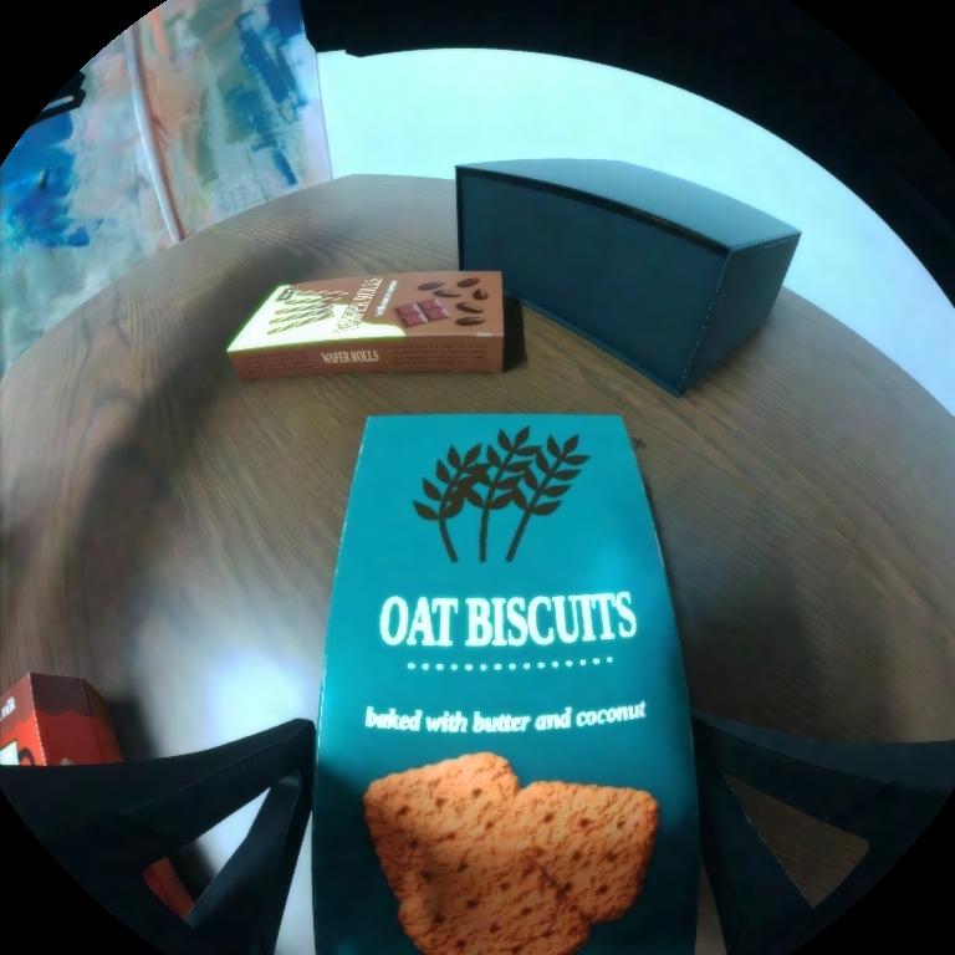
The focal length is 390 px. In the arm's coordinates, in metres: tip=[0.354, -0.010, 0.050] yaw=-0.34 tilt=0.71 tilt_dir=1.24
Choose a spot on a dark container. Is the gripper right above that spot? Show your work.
Dark container: pixel (652, 327)
Spot straight below the gripper: (497, 748)
Offset right in the image ~ 0.081 m
Offset up in the image ~ 0.169 m
Image right, in the arm's axes = (cos(yaw), sin(yaw)) = (cos(-0.34), sin(-0.34)) = (0.943, -0.333)
Image up, in the arm's axes = (-sin(yaw), cos(yaw)) = (0.333, 0.943)
Move = offset right * image right + offset up * image up = 0.081 * (0.943, -0.333) + 0.169 * (0.333, 0.943) = (0.133, 0.132) m
Goal = tip + move = (0.354, -0.010) + (0.133, 0.132) = (0.487, 0.122) m
Length of the move = sqrt(0.133**2 + 0.132**2) = 0.187 m
Lined up (within 0.02 m)? 0.187 >= 0.02, so no
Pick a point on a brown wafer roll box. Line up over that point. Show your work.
Brown wafer roll box: pixel (309, 316)
Spot straight below the gripper: (497, 748)
Offset right in the image ~ -0.096 m
Offset up in the image ~ 0.189 m
Image right, in the arm's axes = (cos(yaw), sin(yaw)) = (cos(-0.34), sin(-0.34)) = (0.943, -0.333)
Image up, in the arm's axes = (-sin(yaw), cos(yaw)) = (0.333, 0.943)
Move = offset right * image right + offset up * image up = -0.096 * (0.943, -0.333) + 0.189 * (0.333, 0.943) = (-0.028, 0.210) m
Goal = tip + move = (0.354, -0.010) + (-0.028, 0.210) = (0.326, 0.200) m
Length of the move = sqrt((-0.028)**2 + 0.210**2) = 0.212 m
Lined up to begin with (within 0.02 m)? 0.212 >= 0.02, so no
